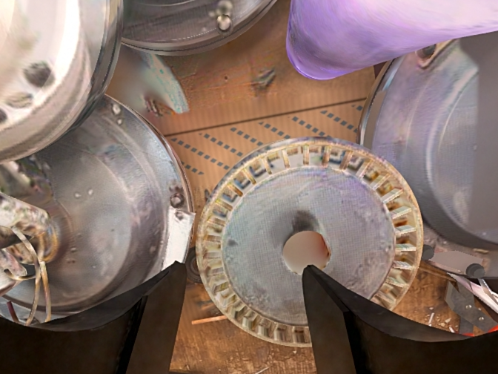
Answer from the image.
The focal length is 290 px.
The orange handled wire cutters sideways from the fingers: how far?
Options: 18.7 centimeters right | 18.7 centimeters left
18.7 centimeters right

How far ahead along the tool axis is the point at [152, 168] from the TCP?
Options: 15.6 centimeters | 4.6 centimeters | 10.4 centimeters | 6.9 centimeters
6.9 centimeters

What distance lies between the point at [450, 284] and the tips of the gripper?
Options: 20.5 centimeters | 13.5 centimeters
20.5 centimeters

